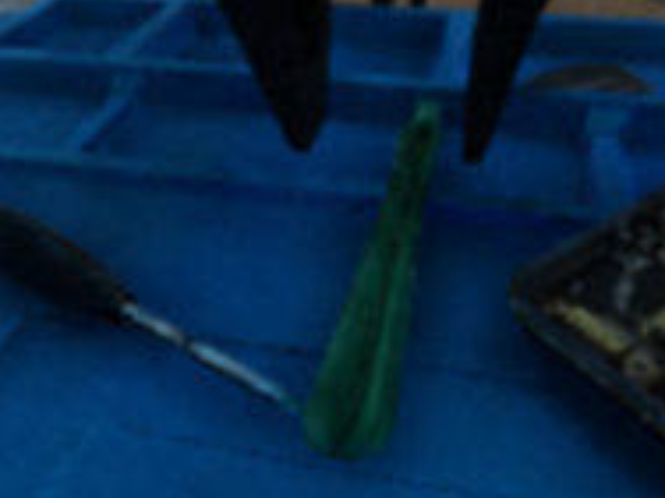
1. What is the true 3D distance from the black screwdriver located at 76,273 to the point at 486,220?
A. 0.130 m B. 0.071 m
B
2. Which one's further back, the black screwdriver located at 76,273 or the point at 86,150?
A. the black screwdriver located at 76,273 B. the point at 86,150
B
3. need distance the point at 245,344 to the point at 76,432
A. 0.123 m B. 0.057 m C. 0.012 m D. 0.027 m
D
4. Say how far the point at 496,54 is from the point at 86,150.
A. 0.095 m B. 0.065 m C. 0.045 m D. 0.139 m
A
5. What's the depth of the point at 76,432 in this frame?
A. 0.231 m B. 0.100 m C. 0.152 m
B
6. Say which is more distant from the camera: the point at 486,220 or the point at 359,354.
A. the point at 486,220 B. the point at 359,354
A
